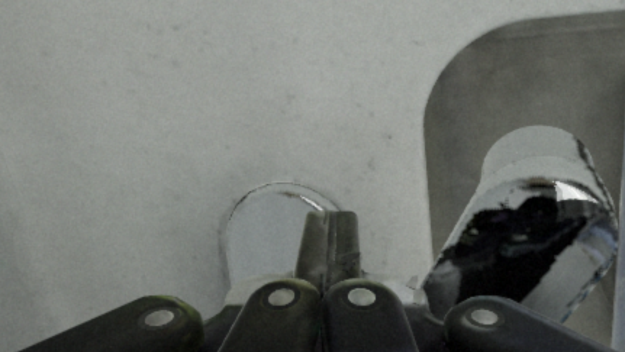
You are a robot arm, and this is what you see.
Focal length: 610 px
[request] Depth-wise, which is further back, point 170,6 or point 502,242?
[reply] point 170,6
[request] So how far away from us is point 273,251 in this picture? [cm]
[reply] 26.6
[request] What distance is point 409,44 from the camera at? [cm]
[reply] 23.3
